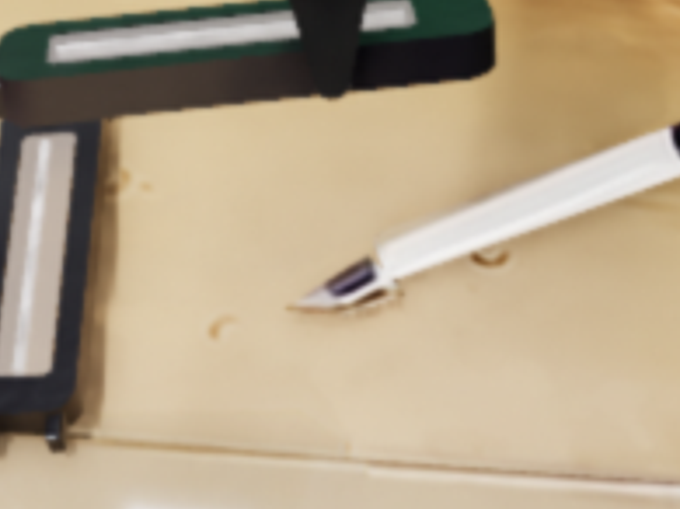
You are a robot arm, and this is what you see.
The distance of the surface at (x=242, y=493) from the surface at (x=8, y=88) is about 135 millimeters.
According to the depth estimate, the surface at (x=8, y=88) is 406 millimeters from the camera.
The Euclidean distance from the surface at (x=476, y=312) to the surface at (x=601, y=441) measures 54 millimeters.
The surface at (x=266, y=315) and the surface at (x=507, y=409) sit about 76 millimeters from each other.
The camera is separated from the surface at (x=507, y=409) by 493 millimeters.
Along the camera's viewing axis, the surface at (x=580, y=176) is 523 millimeters out.
